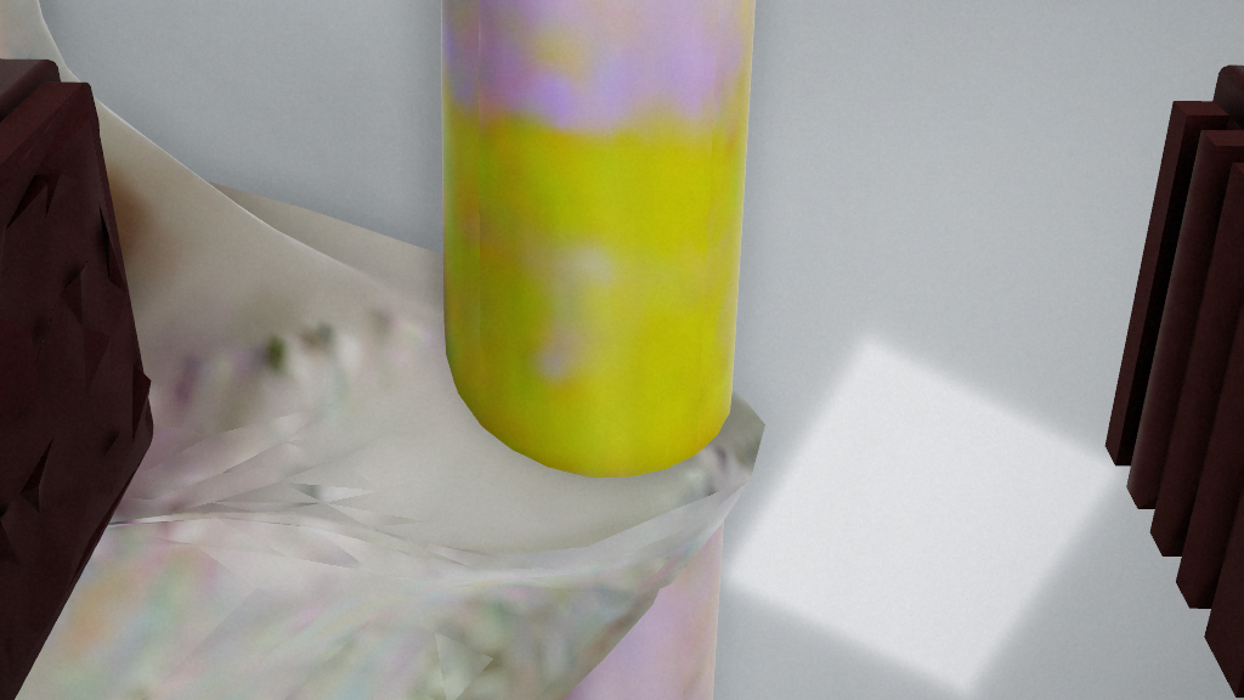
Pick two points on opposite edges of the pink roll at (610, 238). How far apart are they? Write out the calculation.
Real span ≈ 3.0 cm
Edges: (443, 238), (741, 238)
Span in pixels = 741 - 443 = 298 px
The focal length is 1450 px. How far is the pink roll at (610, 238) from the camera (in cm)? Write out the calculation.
Distance from the camera = focal length × real span / span in pixels = 1450 × 3.0 / 298 = 14.6 cm
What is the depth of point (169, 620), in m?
0.130
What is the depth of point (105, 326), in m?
0.073
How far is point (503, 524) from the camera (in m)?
0.141
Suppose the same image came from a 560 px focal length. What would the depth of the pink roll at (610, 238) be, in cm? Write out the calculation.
Distance from the camera = focal length × real span / span in pixels = 560 × 3.0 / 298 = 5.6 cm
